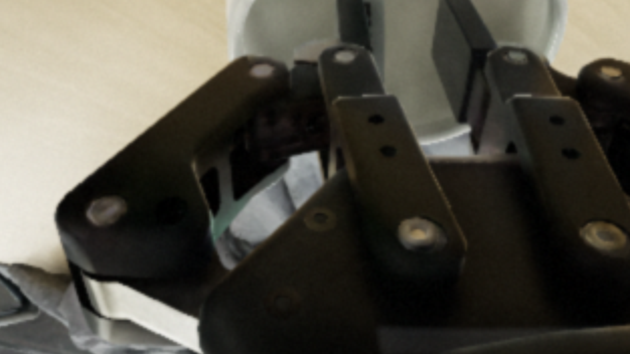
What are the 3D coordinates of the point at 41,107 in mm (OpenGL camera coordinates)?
(-158, 40, -320)

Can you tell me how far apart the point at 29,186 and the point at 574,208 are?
0.38 metres

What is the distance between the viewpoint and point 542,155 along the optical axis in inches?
3.70

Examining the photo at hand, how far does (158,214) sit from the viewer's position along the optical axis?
90mm

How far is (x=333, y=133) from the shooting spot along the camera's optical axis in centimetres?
11.0

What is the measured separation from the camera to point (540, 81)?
119mm

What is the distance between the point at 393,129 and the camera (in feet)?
0.32

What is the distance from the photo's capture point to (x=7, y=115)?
1.067 feet

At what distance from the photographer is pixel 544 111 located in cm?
10.3

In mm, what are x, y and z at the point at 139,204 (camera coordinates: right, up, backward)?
(-27, -4, -89)

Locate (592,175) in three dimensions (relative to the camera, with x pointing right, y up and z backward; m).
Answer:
(0.042, 0.001, -0.090)

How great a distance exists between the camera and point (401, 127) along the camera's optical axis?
9.8 cm

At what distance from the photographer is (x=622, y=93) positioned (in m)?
0.12
